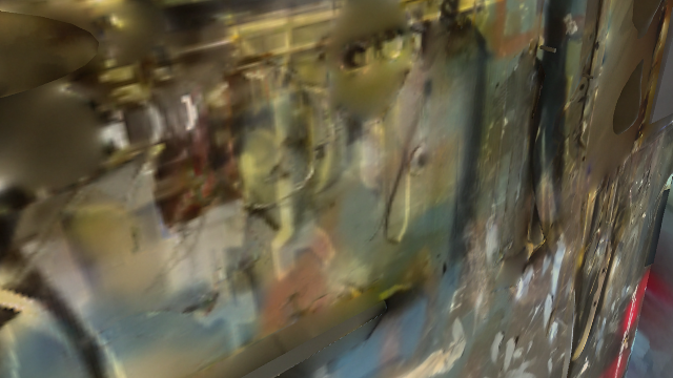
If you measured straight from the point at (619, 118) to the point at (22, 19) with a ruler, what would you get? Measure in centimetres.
approx. 65 centimeters

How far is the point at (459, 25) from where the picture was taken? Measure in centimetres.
approx. 50 centimeters

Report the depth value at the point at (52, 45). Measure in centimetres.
approx. 31 centimeters

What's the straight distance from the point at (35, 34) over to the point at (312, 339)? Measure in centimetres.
approx. 32 centimeters

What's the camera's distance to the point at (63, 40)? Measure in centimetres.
approx. 31 centimeters

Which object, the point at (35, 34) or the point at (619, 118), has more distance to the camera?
the point at (619, 118)

